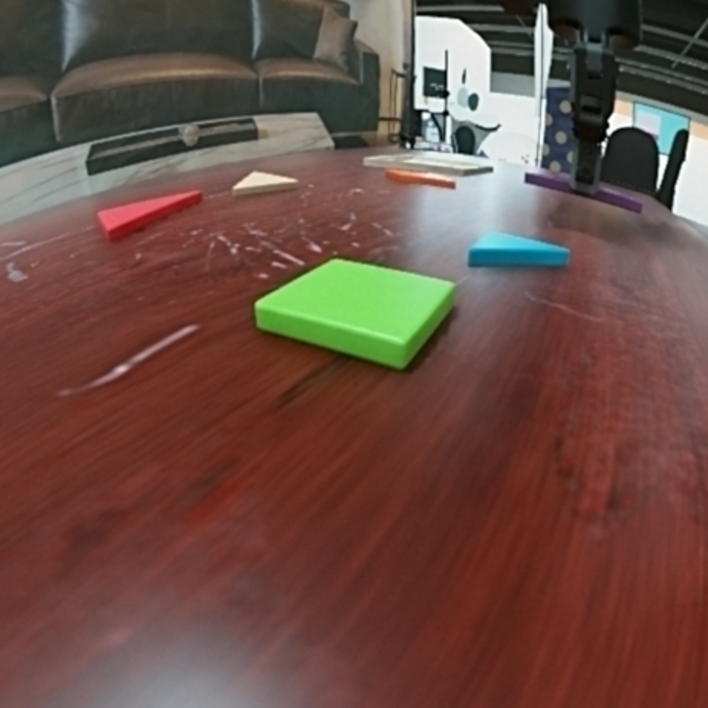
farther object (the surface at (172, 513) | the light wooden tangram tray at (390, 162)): The light wooden tangram tray at (390, 162)
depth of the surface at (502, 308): 6 inches
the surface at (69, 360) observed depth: 4 inches
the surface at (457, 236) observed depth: 10 inches
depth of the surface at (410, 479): 3 inches
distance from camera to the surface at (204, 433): 3 inches
